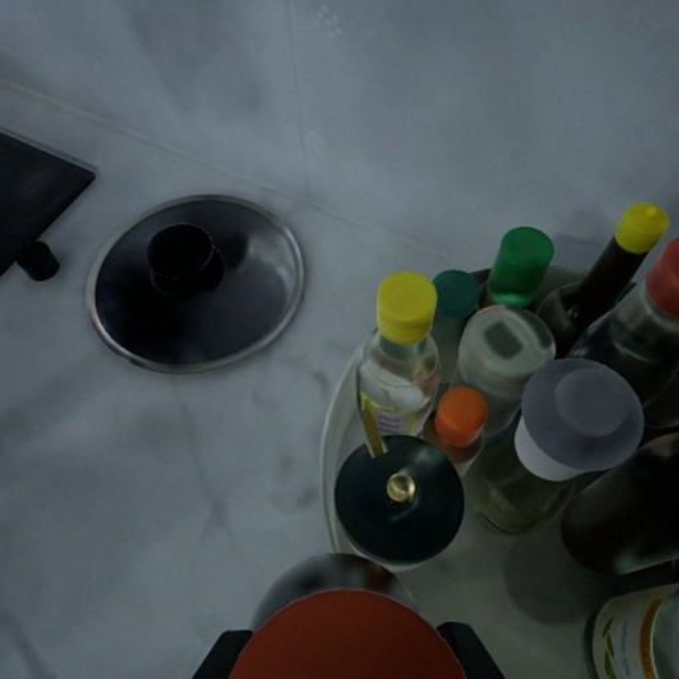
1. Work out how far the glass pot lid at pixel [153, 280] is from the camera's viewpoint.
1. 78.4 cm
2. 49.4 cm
2
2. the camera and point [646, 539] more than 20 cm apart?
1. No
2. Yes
2
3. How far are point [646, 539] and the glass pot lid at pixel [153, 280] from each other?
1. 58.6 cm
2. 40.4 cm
2
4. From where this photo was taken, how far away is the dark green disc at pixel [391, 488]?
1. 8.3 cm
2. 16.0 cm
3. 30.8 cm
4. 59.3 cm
3
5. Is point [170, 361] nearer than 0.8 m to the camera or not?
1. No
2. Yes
2
